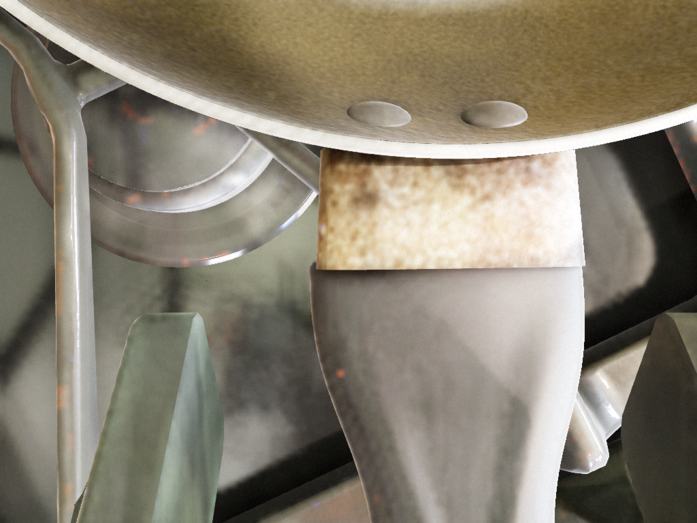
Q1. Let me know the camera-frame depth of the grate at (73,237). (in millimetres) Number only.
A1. 152

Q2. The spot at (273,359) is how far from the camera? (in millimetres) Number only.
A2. 207

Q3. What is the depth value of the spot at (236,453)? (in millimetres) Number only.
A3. 208

